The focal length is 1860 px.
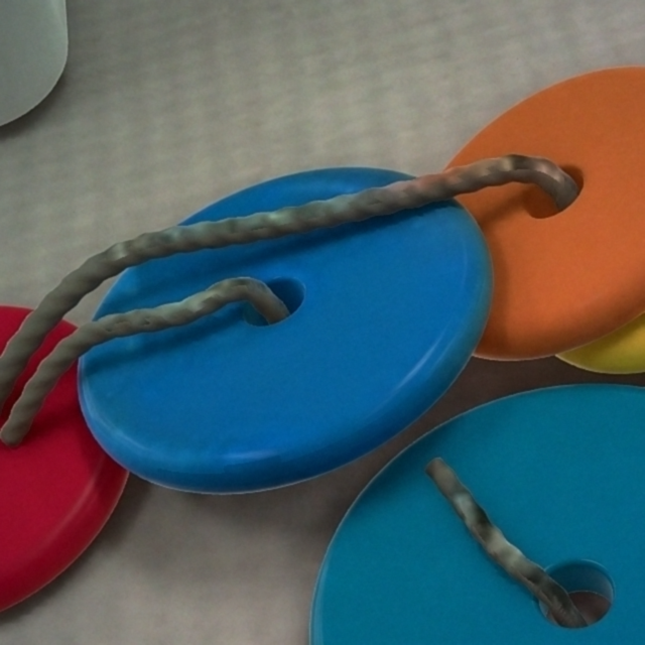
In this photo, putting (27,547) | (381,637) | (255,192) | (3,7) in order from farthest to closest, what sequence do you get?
(3,7)
(255,192)
(27,547)
(381,637)

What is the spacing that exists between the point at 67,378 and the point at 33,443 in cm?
2.0

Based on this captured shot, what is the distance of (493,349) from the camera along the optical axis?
43.4cm

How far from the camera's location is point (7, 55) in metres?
0.531

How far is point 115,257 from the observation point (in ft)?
1.490

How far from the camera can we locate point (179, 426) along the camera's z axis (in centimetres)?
42.4

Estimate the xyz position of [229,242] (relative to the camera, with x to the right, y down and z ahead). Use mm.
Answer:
(-23, -19, 453)

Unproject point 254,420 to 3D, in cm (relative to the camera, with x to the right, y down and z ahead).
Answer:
(-1.5, 2.2, 41.7)

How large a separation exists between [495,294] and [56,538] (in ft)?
0.387

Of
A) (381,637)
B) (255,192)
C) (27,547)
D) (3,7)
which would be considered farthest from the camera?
(3,7)

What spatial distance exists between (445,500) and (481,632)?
35 mm

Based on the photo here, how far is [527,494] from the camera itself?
1.364 feet

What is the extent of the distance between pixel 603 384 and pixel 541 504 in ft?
0.119

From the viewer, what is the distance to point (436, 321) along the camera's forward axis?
42.0 centimetres

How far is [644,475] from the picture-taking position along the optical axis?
41.2cm

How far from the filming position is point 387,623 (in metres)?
0.402

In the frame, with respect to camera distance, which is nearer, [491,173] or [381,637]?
[381,637]

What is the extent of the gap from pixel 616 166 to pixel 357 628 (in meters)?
0.127

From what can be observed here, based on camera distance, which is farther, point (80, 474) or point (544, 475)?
point (80, 474)

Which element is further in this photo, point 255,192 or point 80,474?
point 255,192

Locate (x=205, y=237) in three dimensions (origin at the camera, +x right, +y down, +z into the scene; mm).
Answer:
(-29, -21, 452)

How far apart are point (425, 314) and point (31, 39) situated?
17.5 cm

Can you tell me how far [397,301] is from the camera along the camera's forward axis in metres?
0.430
